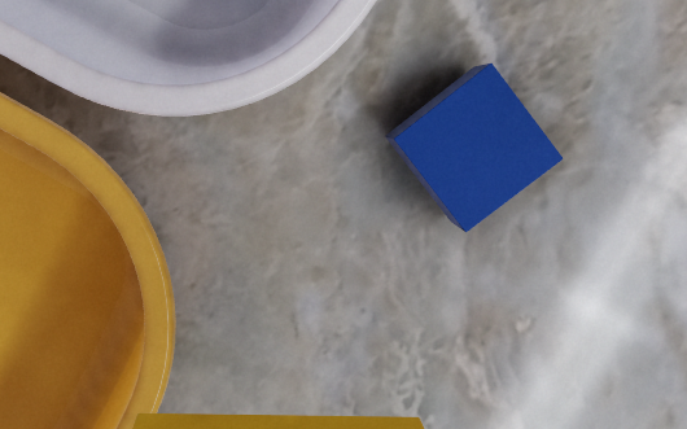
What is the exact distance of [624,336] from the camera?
0.818 ft

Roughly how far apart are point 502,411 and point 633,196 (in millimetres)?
76

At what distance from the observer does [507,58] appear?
23.6 cm

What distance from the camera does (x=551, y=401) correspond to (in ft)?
0.822

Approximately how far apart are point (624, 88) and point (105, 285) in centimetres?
16.3

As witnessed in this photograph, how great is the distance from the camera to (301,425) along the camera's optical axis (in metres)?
0.105

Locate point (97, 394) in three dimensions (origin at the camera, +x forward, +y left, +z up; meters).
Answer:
(0.235, 0.074, -0.054)

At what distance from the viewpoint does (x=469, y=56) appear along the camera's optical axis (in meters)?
0.235

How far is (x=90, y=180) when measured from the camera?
165 millimetres

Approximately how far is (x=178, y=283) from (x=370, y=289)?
5.8 centimetres

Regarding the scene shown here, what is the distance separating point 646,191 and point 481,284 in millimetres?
55

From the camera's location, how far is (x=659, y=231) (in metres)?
0.246

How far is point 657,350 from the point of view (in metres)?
0.251

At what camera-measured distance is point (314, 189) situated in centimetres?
23.7

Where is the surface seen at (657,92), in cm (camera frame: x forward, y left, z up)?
(24.0, -9.1, 3.5)

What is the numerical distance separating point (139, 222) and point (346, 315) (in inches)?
3.63

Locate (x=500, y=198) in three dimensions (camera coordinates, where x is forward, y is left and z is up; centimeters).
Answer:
(21.6, -4.1, 0.4)
